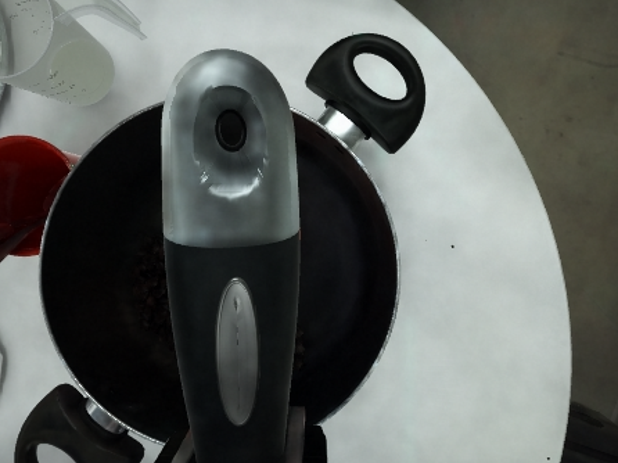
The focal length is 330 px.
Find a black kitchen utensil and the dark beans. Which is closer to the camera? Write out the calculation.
Black kitchen utensil: at (222, 197), depth ≈ 6.3 cm
Dark beans: at (160, 312), depth ≈ 30.4 cm
Compare the depths: 6.3 < 30.4
Answer: black kitchen utensil
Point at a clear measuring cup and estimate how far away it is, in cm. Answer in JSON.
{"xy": [33, 58], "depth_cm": 31.2}
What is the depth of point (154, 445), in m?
0.332
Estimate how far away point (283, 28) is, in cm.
32.4
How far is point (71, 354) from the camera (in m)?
0.230
